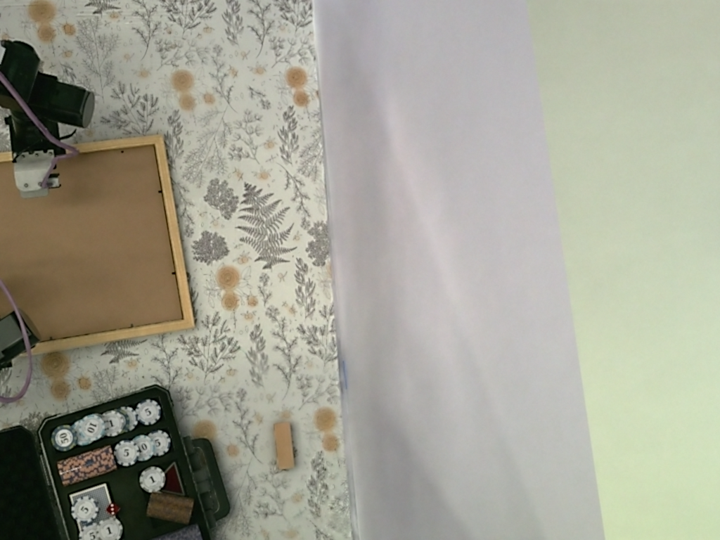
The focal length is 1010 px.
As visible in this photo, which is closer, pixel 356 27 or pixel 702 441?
pixel 356 27

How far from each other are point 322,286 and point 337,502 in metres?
0.367

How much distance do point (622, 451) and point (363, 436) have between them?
4.003 ft

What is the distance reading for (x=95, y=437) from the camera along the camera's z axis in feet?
5.172

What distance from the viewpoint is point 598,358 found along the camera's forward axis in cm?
265.9

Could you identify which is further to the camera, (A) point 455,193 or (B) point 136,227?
(B) point 136,227

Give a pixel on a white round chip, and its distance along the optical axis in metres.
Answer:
(128,453), 1.590 metres

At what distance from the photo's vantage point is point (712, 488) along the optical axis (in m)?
2.655

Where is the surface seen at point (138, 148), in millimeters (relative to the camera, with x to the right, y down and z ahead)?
(-377, -208, 1722)

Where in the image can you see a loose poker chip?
(60, 439)

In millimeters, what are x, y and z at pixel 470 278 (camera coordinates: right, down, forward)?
(118, 9, 1079)

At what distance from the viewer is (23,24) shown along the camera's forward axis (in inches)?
68.30

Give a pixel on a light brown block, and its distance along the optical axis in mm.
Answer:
(281, 427), 1677 mm

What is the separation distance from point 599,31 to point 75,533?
2028mm

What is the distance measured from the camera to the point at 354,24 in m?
1.542

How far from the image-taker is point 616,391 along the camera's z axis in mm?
2651

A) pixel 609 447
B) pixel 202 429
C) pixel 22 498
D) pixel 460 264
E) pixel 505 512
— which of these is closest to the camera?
pixel 505 512

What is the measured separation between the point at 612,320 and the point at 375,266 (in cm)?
137.0

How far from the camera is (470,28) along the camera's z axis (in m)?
1.039

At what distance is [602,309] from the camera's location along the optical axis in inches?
105.87
